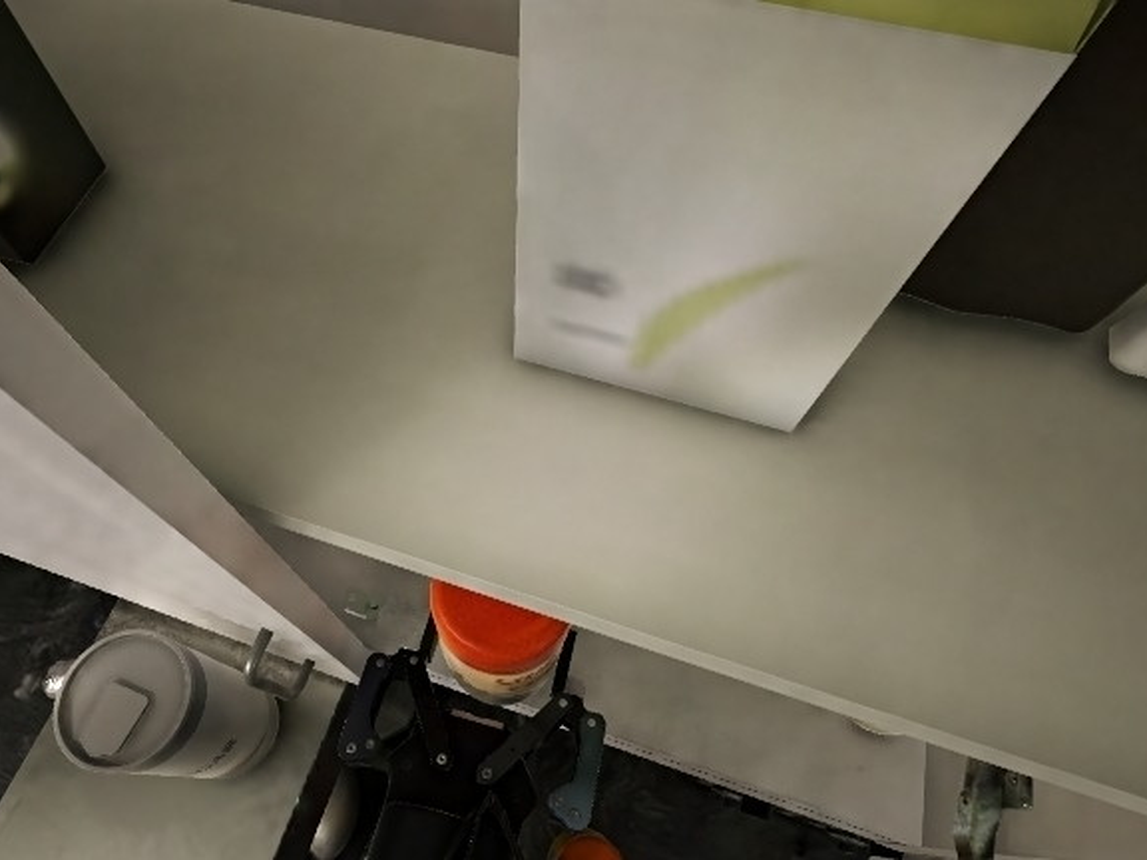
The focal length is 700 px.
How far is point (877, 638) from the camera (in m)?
0.241
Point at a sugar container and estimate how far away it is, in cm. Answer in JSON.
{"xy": [200, 719], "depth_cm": 41.6}
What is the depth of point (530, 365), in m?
0.297
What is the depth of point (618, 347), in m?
0.268
